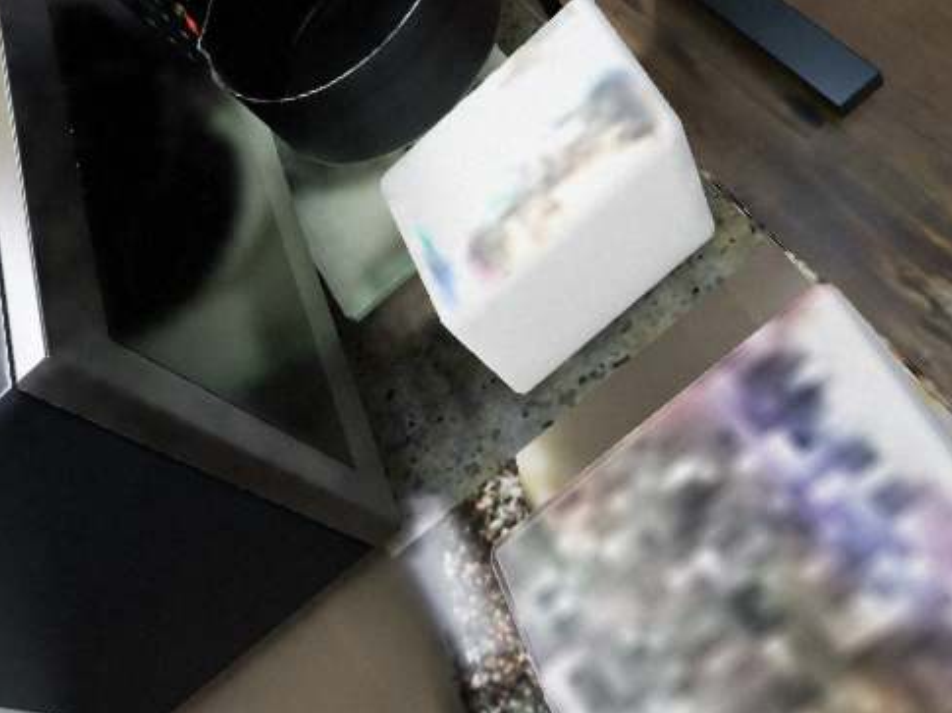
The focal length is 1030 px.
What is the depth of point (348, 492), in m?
0.61
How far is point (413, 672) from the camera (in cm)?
63.1
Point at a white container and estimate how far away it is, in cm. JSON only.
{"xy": [550, 203], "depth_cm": 56.1}
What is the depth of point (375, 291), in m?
0.74
